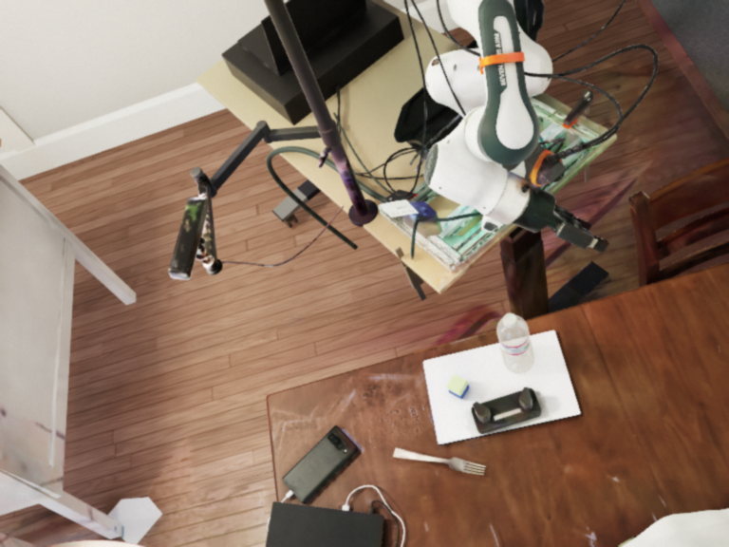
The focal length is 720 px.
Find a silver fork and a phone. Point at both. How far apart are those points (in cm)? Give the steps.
Silver fork: pixel (401, 453), depth: about 152.2 cm
Phone: pixel (308, 472), depth: about 154.6 cm
Gap across the image: about 20.6 cm
Depth gap = 154.6 - 152.2 = 2.4 cm
Straight-line distance = sqrt(gap across the image^2 + depth gap^2) = sqrt(20.6^2 + 2.4^2) = 20.7 cm
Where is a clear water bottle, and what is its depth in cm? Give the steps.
Pixel: (522, 353)
Edges: (500, 348), (531, 341)
Apparent size = sqrt((531 - 500)^2 + (348 - 341)^2) = 32 px
Physical size: about 6.3 cm
Distance = focal length * physical size / apparent size = 720 * 6.3 / 32 = 141.8 cm
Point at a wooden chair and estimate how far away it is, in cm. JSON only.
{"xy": [672, 207], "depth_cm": 150.2}
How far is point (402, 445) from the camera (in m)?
1.534
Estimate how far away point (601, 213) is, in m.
2.596
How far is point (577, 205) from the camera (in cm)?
264.1
